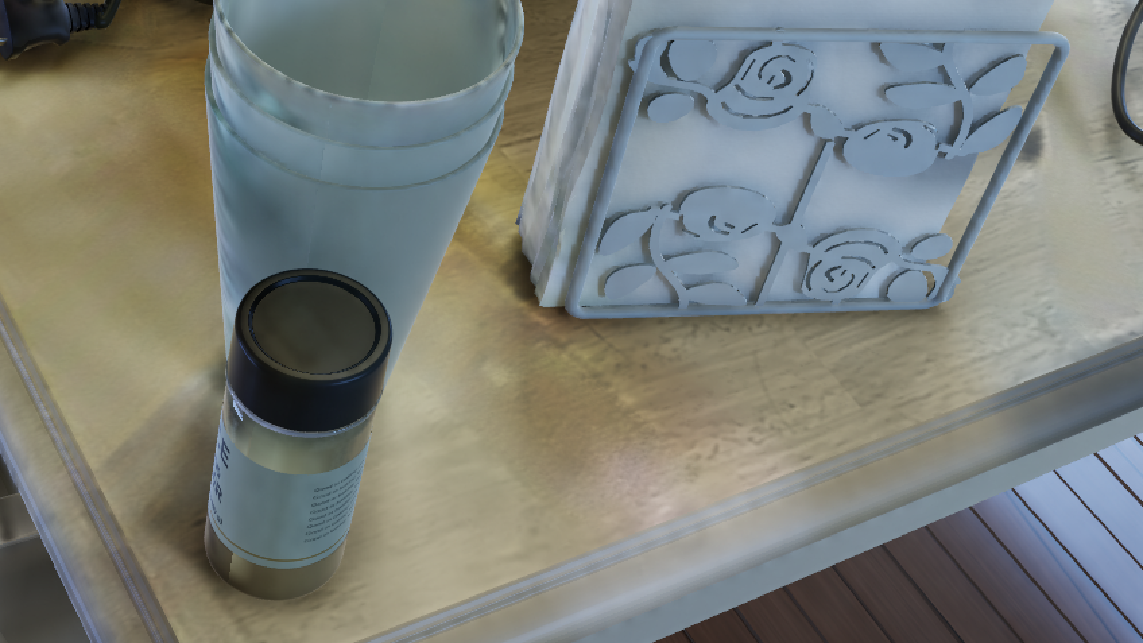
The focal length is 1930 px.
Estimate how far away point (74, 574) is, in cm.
59.2
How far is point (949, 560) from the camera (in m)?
1.810
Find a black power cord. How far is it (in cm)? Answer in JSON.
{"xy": [10, 22], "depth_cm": 73.2}
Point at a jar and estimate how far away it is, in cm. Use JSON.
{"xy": [312, 450], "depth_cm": 53.7}
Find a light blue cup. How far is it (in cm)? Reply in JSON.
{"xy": [449, 150], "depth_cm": 54.2}
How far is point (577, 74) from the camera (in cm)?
65.3
